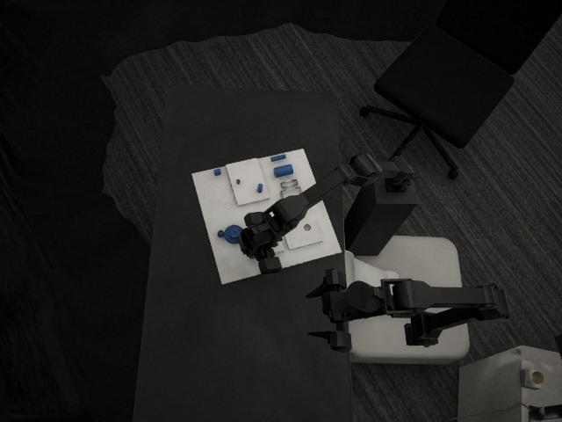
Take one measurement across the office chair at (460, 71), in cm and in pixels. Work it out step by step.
Physical size ≈ 47.2 cm
Endpoints: (412, 40), (502, 98)
Apparent size = √((502 − 412)² + (98 − 40)²) = 107 px
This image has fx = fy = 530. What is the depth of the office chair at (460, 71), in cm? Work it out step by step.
Distance = focal length × physical size / apparent size = 530 × 47.2 / 107 = 233.8 cm
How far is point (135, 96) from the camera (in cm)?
271.5
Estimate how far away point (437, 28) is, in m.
2.469
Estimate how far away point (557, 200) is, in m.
2.694
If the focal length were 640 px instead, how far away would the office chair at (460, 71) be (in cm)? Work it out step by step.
Distance = focal length × physical size / apparent size = 640 × 47.2 / 107 = 282.3 cm
